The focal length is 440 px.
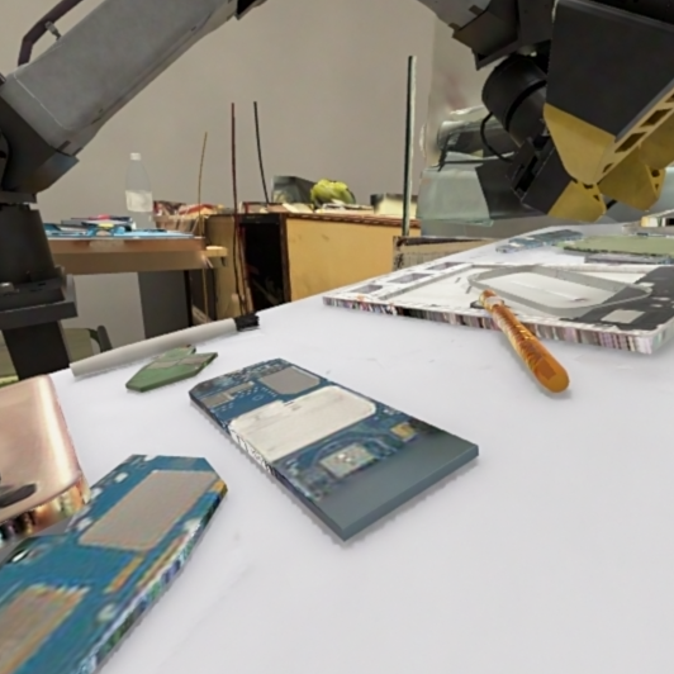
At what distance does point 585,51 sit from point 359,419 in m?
0.16

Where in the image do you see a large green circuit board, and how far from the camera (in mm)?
(659, 243), 308 mm

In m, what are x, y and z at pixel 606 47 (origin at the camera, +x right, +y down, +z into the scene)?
(0.099, -0.105, 0.164)

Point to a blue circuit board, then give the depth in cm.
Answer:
(274, 400), 16.6 cm

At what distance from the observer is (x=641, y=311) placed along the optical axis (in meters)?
0.19

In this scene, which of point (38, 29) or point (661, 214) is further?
point (661, 214)

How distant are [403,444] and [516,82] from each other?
1.489 feet

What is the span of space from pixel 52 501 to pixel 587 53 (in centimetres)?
23.3

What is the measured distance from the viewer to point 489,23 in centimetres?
42.6

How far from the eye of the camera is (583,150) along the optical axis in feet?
0.62

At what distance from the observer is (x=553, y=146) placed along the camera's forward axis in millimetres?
383

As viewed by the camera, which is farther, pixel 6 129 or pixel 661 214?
pixel 661 214

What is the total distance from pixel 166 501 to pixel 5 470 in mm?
59

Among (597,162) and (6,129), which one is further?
(6,129)

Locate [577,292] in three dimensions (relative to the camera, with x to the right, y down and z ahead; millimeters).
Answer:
(133, -24, 241)

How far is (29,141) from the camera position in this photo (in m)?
0.35

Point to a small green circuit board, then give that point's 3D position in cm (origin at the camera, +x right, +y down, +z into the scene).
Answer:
(148, 379), at (-9.2, 2.2, 21.8)

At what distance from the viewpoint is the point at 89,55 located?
0.35 metres

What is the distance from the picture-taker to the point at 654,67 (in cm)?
15.3

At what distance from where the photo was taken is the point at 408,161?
0.71 m
